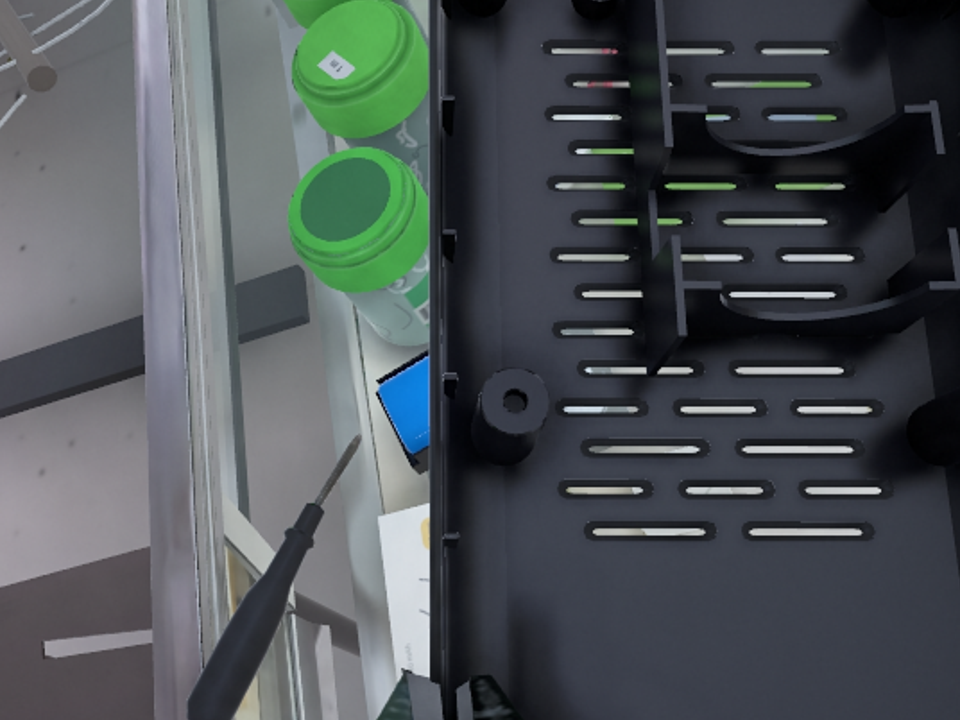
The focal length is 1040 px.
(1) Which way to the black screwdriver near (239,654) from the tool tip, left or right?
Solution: From the hand's current position, the black screwdriver near (239,654) is to the left.
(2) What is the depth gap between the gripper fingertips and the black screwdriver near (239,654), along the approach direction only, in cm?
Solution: Projected onto the approach axis, the distance from the fingertips to the black screwdriver near (239,654) comes to 17.7 centimetres.
